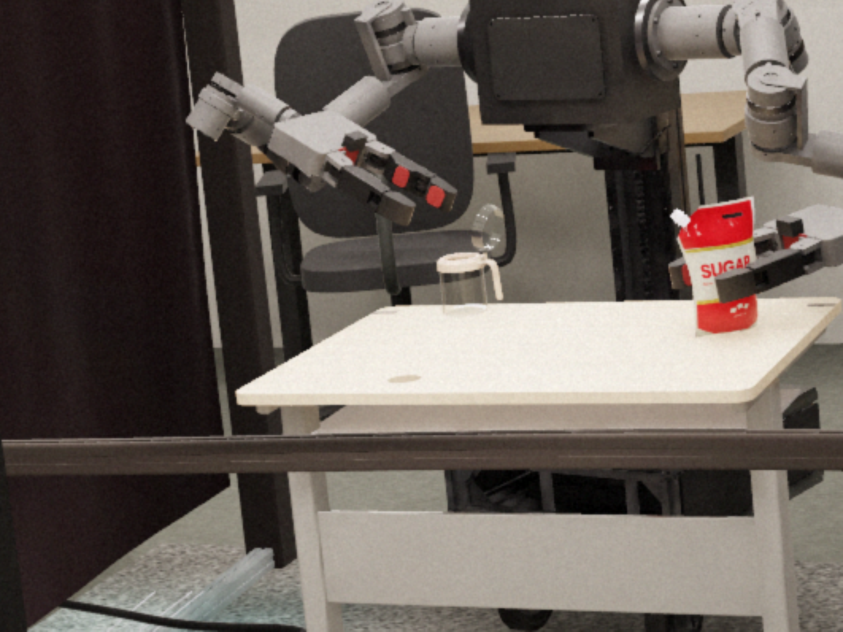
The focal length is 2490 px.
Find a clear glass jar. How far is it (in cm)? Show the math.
Location: (454, 273)
Opposite edges: (439, 259), (494, 260)
Span in the image = √((494 − 439)² + (260 − 259)²) = 55 px
Real span ≈ 9.3 cm
Distance from the camera = focal length × real span ÷ span in the image = 2490 × 9.3 ÷ 55 = 421.0 cm
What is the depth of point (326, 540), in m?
3.910
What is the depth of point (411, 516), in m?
3.840
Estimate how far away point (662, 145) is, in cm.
460.5
